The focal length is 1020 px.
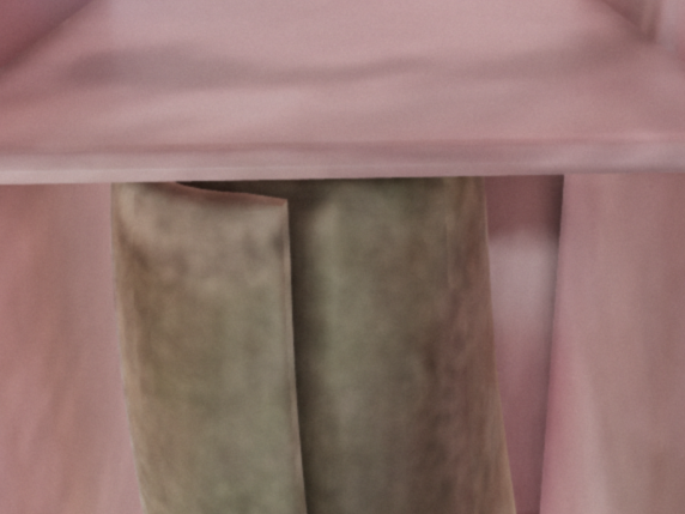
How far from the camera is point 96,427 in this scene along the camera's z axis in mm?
117

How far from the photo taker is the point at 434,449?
0.288 ft

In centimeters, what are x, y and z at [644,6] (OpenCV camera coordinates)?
(2.9, -2.4, 9.5)

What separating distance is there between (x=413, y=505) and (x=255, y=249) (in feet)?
0.094

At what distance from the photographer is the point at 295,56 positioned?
0.088 meters

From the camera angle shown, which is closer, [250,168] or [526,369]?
[250,168]

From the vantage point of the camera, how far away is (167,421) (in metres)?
0.082

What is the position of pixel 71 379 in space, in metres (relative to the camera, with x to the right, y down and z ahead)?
(-0.028, 0.013, 0.107)

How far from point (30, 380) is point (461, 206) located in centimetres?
4.2

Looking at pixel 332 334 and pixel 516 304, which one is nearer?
pixel 332 334

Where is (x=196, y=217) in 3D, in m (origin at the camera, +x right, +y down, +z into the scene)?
(-0.011, -0.003, 0.075)

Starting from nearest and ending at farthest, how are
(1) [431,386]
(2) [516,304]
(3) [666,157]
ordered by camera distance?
1. (3) [666,157]
2. (1) [431,386]
3. (2) [516,304]

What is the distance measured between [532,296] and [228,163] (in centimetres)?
8.5

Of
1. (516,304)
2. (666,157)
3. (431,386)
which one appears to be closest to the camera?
(666,157)

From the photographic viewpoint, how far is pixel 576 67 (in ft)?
0.272

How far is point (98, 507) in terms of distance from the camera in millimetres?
118

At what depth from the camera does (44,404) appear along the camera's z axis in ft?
0.321

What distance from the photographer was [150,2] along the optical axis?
0.115 meters

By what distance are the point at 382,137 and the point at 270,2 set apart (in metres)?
0.053

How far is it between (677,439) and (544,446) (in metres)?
0.066

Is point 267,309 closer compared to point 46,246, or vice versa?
point 267,309

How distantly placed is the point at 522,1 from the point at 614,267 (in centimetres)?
3.1

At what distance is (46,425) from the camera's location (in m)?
0.098
